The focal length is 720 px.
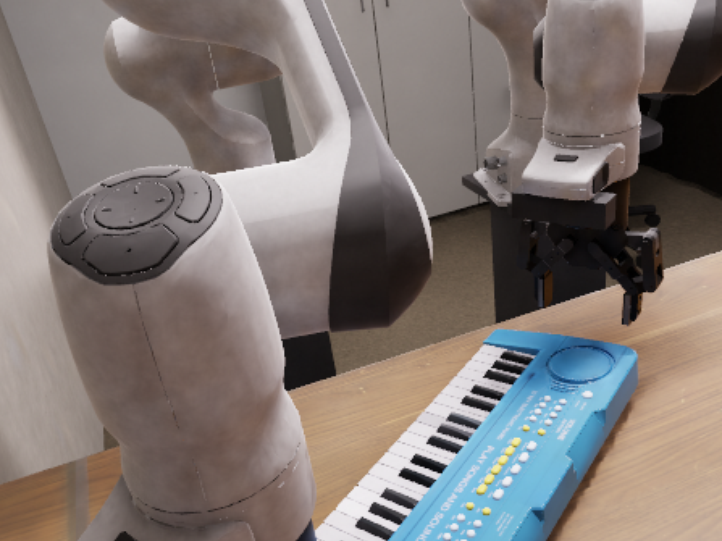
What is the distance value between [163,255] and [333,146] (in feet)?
0.477

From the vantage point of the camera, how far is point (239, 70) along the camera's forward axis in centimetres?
90.1

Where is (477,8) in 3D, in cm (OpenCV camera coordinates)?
(16.3, -36.5, 102.4)

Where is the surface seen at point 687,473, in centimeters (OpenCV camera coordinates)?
(29.1, 18.2, 63.4)

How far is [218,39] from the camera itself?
47.0cm

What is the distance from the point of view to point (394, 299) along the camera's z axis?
368mm

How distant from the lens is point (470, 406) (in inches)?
27.63

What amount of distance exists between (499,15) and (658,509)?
2.300ft

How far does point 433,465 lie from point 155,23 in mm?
419

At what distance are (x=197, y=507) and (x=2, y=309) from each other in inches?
54.87

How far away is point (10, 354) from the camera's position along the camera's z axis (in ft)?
4.828

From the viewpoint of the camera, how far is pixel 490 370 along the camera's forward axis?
2.426 ft

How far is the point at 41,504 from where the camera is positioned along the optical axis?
0.707m

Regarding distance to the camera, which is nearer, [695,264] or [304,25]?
[304,25]

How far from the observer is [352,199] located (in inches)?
14.00

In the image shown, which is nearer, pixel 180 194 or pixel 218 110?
pixel 180 194

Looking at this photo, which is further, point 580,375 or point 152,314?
point 580,375
